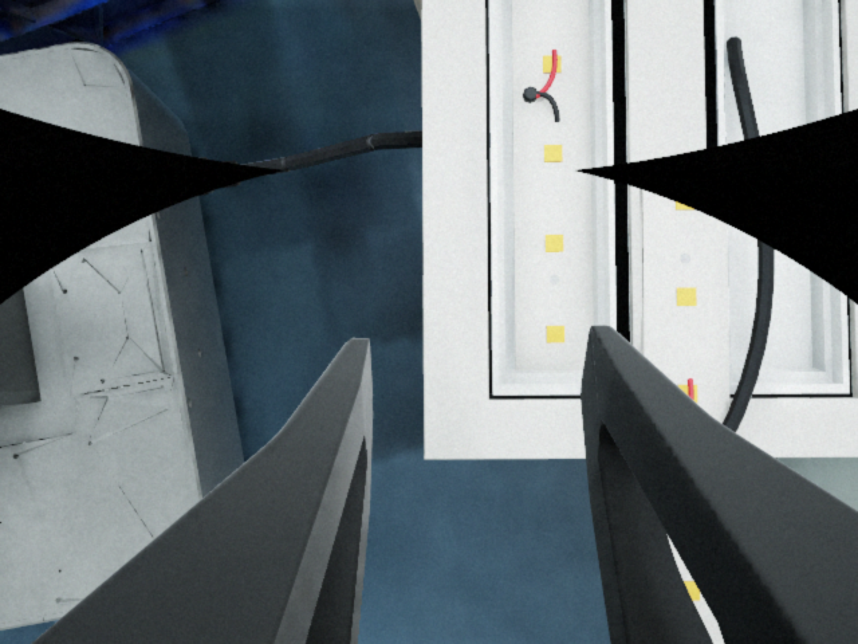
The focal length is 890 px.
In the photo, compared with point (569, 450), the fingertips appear higher.
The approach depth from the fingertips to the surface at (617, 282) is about 0.05 meters.
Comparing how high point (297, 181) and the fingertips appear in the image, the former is higher.
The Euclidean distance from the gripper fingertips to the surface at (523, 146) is 0.08 meters.
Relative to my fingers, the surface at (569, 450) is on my right.
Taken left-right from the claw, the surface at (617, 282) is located 0.03 meters right.
